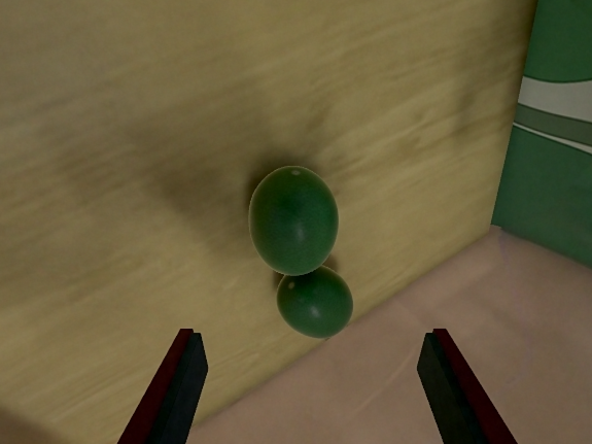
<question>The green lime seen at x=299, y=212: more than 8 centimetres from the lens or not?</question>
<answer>Yes</answer>
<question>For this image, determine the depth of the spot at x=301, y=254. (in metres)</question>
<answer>Around 0.174 metres</answer>
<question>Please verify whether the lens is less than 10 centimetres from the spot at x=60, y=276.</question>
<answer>No</answer>
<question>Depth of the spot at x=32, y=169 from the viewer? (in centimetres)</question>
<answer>Around 14.7 centimetres</answer>
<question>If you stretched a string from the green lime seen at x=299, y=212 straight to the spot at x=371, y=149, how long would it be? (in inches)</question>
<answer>Around 3.9 inches</answer>
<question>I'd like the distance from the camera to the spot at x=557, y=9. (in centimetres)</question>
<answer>Around 22.5 centimetres</answer>
